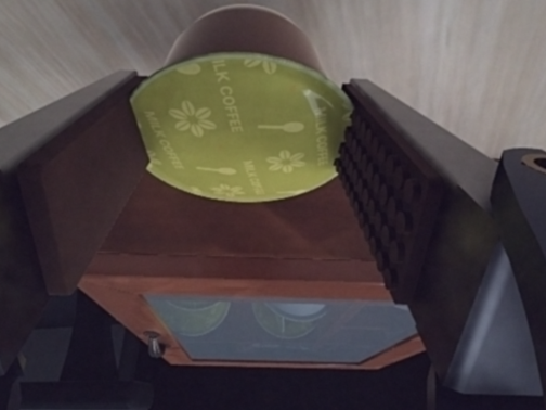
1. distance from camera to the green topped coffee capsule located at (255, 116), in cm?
8 centimetres
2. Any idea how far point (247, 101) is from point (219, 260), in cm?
9 centimetres
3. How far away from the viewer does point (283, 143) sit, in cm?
9 centimetres
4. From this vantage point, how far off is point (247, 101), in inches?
3 inches
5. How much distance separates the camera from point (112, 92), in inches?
3 inches
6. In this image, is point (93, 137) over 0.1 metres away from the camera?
No
